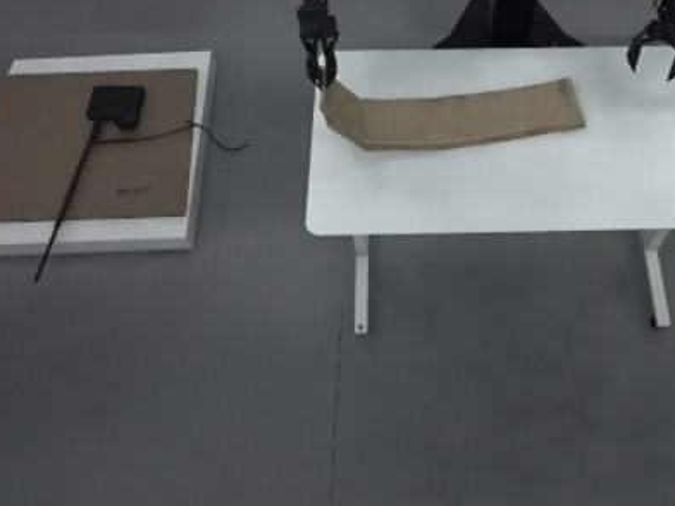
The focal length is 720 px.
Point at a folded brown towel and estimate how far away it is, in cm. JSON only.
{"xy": [338, 105], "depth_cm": 179.7}
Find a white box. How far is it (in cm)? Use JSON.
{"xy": [83, 234], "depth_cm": 252.1}
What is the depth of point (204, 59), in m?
2.95
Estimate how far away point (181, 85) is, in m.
2.86
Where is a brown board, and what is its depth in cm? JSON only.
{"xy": [9, 143], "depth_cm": 270.7}
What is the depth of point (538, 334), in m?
2.45
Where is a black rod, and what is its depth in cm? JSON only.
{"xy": [131, 104], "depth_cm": 274.9}
